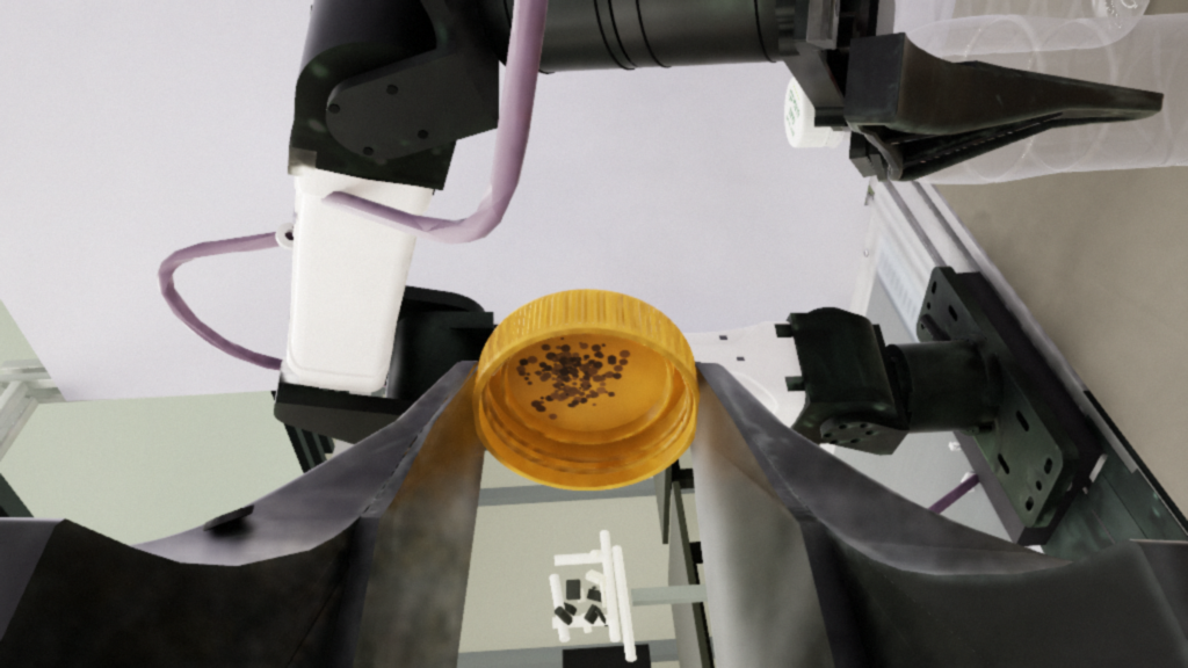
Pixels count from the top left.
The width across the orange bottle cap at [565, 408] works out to 39 mm.
